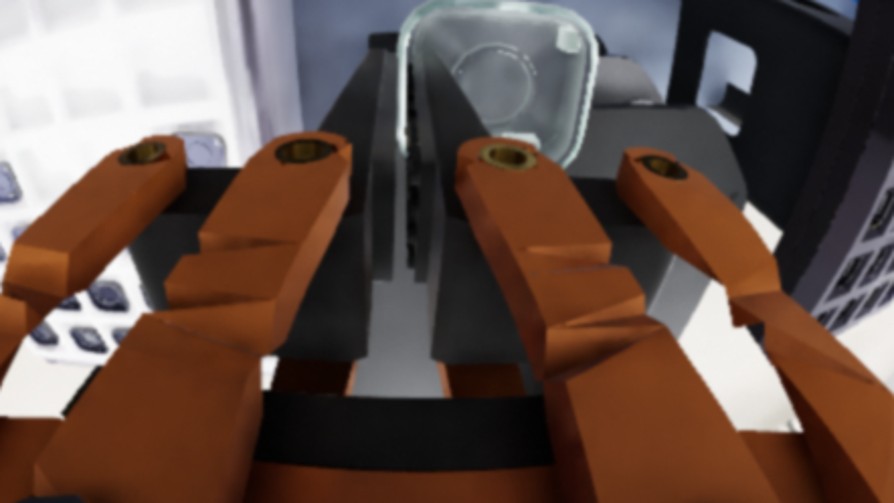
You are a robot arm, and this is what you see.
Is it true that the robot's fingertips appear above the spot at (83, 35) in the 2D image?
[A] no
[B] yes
A

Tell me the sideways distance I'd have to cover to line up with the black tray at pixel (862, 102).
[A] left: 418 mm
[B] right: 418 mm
B

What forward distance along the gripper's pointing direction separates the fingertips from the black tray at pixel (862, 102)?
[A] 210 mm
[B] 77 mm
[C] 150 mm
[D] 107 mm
C

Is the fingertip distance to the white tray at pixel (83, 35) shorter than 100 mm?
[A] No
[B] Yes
A

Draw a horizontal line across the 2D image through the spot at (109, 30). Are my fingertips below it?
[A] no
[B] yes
B

